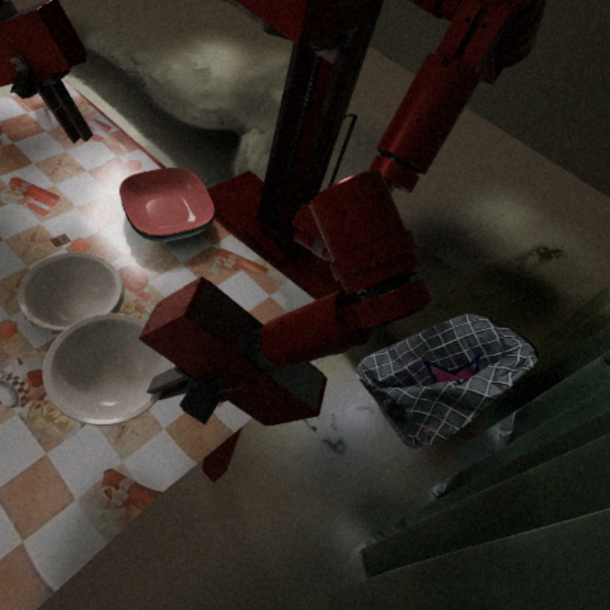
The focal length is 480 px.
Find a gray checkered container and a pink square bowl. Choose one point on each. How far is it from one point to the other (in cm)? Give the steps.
Gray checkered container: at (456, 365), depth: about 118.6 cm
Pink square bowl: at (174, 188), depth: about 86.0 cm
Difference across the image: about 72.7 cm
Depth difference = 118.6 - 86.0 = 32.6 cm
Total distance = sqrt(difference across the image^2 + depth difference^2) = sqrt(72.7^2 + 32.6^2) = 79.7 cm
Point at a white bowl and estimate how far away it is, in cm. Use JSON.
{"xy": [57, 306], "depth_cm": 69.3}
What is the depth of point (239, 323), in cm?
41.0
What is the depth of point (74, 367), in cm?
56.1
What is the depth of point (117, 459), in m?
0.599
